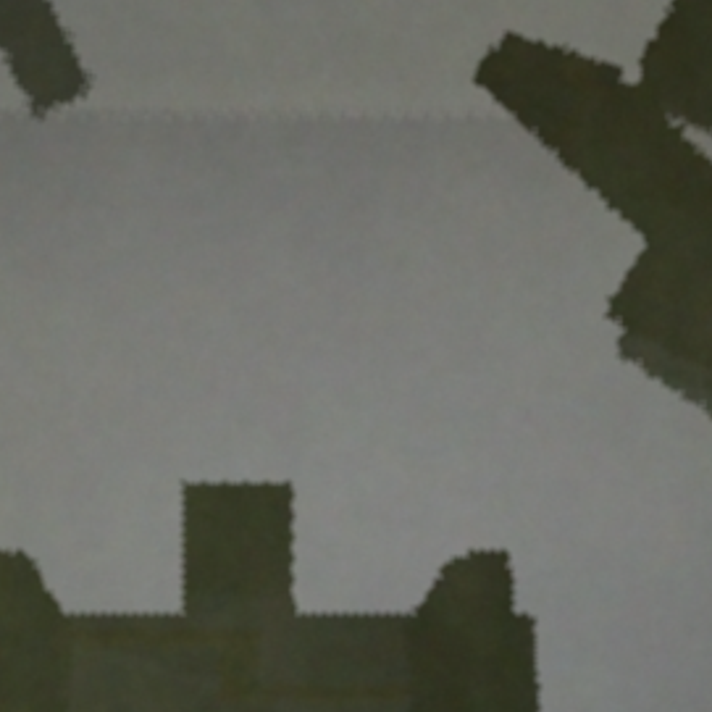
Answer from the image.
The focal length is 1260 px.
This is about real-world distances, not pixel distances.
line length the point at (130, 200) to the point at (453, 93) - 4 cm
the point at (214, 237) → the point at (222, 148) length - 1 cm
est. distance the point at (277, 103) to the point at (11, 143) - 3 cm
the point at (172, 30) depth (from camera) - 14 cm
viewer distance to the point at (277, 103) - 14 cm
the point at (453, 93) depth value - 15 cm
